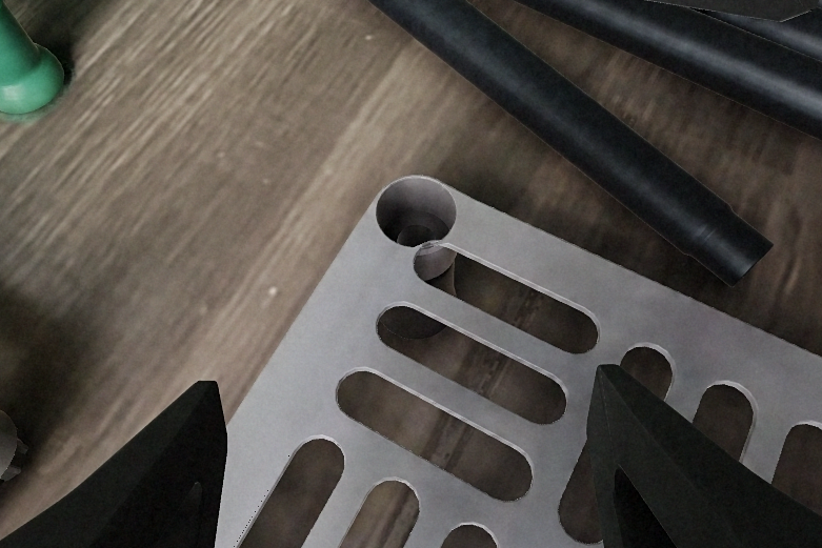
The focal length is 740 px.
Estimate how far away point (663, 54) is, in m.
0.279
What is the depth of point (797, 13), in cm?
15.7
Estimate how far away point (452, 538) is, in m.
0.218
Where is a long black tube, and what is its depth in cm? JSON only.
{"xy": [712, 219], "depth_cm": 23.8}
